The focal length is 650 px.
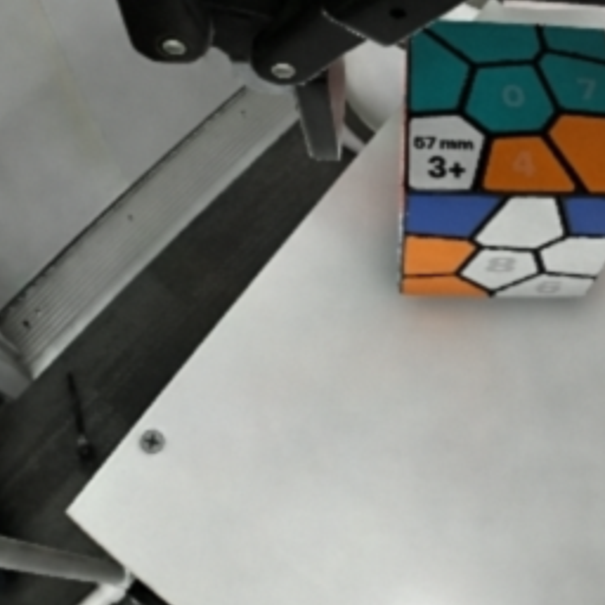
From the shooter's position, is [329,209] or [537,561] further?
[329,209]

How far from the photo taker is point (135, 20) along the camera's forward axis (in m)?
0.095

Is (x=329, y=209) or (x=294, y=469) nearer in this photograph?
(x=294, y=469)

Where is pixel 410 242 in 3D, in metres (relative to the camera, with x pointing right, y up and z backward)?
(0.027, 0.015, -0.161)

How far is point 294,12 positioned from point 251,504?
0.129 meters

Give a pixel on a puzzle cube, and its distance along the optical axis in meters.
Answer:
(511, 204), 0.141 meters

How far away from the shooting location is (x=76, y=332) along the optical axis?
42.87 inches

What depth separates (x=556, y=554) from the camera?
159 millimetres

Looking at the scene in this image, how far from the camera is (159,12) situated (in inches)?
3.68

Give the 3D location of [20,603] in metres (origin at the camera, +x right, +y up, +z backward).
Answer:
(-0.451, -0.494, -0.915)

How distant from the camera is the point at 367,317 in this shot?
0.192 metres

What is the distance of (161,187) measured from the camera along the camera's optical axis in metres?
1.184

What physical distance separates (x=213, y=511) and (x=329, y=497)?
3.1 centimetres

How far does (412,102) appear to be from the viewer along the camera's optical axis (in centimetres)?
15.0

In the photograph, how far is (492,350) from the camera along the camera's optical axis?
18.3cm

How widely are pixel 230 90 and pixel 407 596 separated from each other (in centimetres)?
118.0

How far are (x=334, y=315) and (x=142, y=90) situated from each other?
0.955 metres
